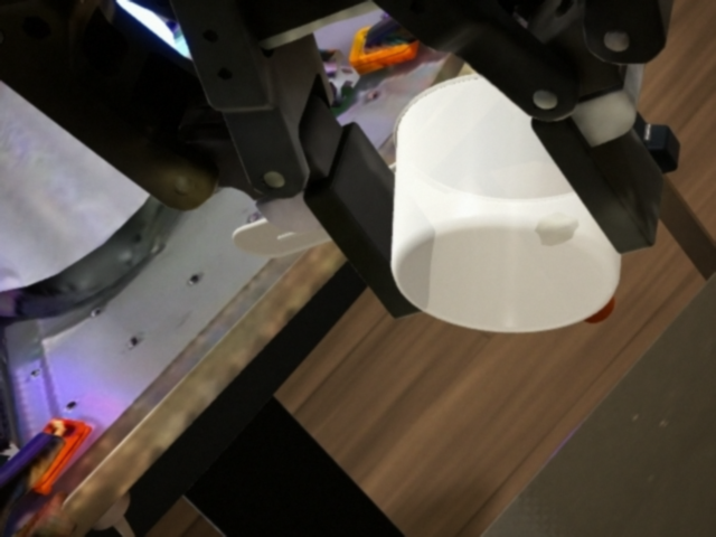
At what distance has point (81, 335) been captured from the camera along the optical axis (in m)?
0.985

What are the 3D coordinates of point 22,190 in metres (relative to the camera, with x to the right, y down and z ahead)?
(-0.153, -0.036, 0.957)

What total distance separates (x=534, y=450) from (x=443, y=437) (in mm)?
114

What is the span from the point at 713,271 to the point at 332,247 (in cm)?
22.0

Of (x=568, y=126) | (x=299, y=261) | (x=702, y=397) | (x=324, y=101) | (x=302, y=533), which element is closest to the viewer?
(x=568, y=126)

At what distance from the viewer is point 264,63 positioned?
38.5cm

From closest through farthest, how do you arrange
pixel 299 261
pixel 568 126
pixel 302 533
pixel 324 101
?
pixel 568 126 < pixel 324 101 < pixel 299 261 < pixel 302 533

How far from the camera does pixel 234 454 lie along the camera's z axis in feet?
3.329

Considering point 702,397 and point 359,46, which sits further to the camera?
point 359,46

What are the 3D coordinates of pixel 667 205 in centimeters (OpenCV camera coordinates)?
(15.3, -3.1, 103.4)

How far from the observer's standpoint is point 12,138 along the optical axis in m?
0.944

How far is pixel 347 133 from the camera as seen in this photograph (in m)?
0.418

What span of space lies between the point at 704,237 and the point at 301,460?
0.753ft

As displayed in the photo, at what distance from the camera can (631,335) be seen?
2006 mm

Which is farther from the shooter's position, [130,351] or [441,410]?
[441,410]

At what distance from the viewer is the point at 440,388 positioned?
210.6 centimetres

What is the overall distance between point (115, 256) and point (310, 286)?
98 mm

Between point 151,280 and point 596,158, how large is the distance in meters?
0.611

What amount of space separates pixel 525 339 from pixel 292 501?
106.0 cm

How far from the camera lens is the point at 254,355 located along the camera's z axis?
3.134ft

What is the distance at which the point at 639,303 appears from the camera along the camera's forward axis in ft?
6.653

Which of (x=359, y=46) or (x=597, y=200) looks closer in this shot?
(x=597, y=200)

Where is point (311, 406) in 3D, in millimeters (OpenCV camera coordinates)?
(-49, 145, 2197)
